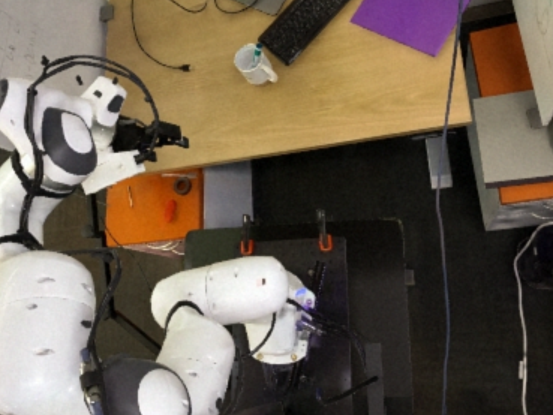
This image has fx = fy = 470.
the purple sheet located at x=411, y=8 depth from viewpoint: 4.4ft
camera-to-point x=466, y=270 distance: 6.1ft
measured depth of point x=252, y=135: 4.7ft
